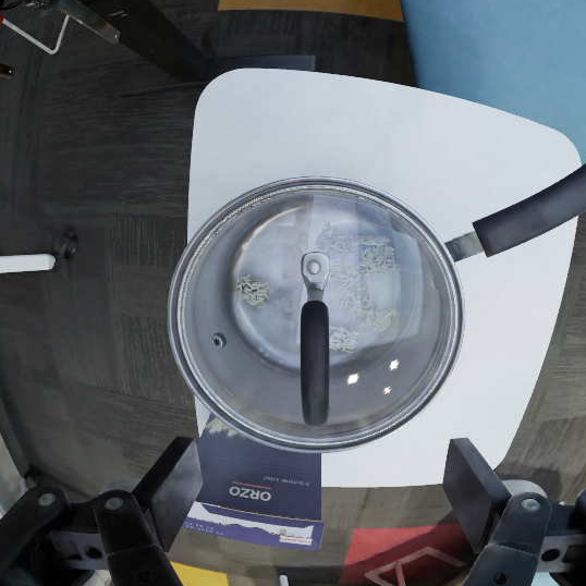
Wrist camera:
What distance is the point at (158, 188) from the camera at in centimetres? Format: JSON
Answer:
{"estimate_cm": 89.3}
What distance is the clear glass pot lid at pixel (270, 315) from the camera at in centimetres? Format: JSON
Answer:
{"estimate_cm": 18.0}
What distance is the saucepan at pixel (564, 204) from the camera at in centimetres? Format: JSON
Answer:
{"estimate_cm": 14.3}
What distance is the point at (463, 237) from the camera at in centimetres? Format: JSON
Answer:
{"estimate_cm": 17.9}
